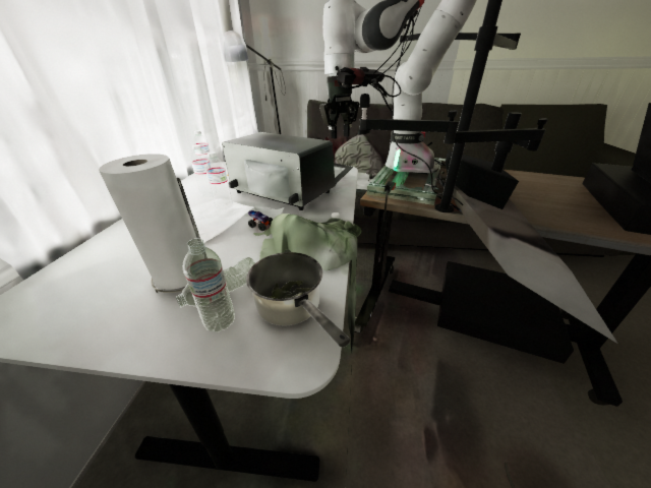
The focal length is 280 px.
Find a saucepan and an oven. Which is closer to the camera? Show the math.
Saucepan: at (308, 272), depth ≈ 63.7 cm
Oven: at (297, 168), depth ≈ 90.1 cm
Compare the depths: 63.7 < 90.1
Answer: saucepan
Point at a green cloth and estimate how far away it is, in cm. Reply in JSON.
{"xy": [310, 236], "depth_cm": 75.8}
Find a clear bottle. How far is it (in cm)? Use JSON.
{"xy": [215, 311], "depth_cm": 51.6}
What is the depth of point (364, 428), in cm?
108.2
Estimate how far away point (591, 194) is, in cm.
108.5
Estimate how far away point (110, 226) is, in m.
0.922
